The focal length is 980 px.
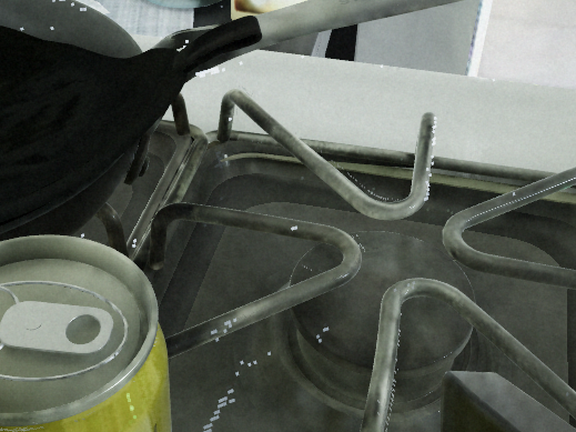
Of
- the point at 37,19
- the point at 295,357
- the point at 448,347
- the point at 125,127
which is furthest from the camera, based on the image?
the point at 37,19

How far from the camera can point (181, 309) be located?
1.421ft

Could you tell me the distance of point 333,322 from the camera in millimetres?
390

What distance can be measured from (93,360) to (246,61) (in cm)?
36.7

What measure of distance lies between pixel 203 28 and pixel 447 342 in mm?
161

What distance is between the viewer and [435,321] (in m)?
0.396

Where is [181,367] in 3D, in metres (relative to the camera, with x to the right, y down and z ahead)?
(-0.045, 0.063, 0.410)

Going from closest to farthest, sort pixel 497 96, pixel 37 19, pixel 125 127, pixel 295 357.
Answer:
pixel 125 127 → pixel 295 357 → pixel 37 19 → pixel 497 96

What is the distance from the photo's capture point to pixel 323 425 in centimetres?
39.0

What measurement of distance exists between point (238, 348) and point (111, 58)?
0.137m

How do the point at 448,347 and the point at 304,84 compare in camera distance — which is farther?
the point at 304,84

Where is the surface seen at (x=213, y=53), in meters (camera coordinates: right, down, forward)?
(-0.028, -0.060, 0.361)

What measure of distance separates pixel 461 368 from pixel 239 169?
15.7 centimetres

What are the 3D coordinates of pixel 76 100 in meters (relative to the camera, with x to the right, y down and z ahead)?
(-0.086, -0.047, 0.389)

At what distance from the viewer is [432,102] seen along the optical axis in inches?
20.85

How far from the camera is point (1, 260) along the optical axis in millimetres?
222

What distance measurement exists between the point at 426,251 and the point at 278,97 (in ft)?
0.491

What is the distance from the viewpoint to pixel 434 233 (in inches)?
19.34

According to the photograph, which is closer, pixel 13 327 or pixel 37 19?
pixel 13 327

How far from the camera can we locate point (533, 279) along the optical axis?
0.387 metres

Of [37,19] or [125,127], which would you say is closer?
[125,127]

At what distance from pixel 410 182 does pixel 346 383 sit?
140 mm

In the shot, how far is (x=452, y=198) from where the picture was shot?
50.0 cm
